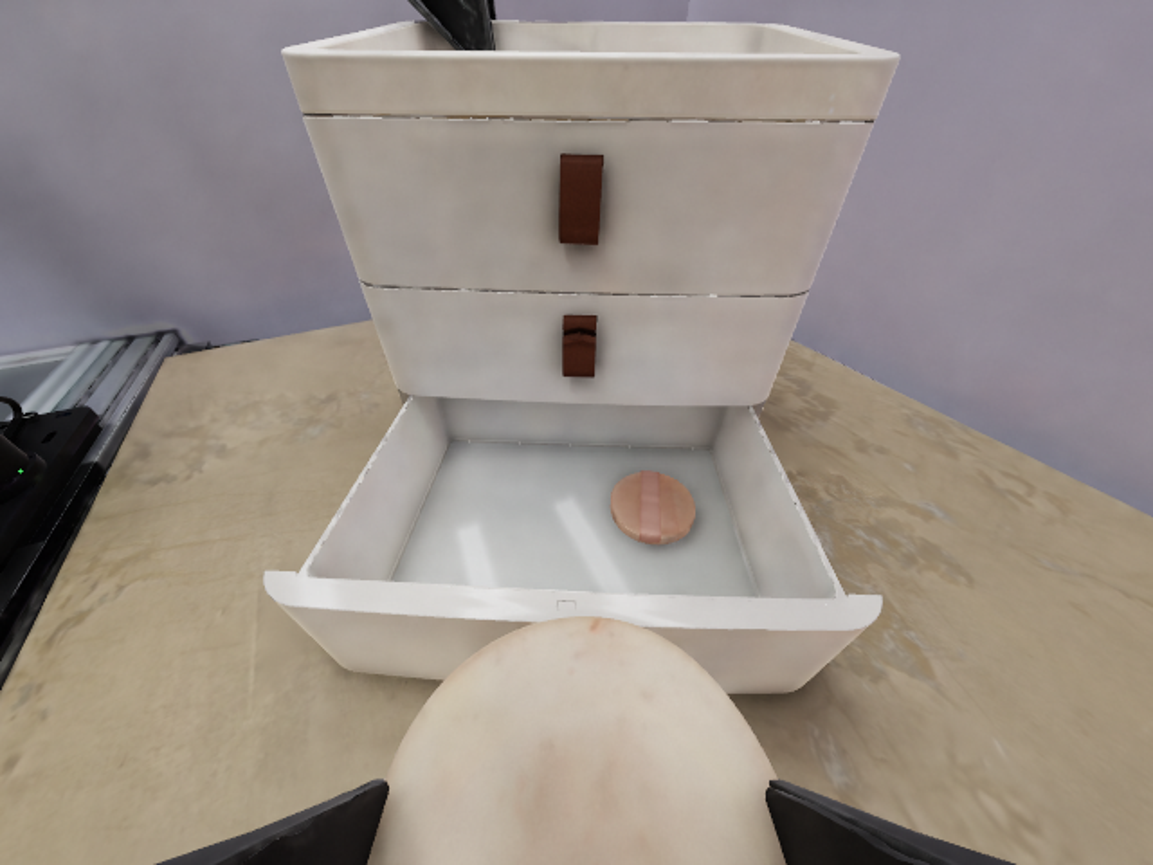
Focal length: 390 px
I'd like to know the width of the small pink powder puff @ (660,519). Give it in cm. 5.9
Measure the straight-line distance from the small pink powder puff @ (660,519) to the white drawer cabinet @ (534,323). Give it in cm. 15.3
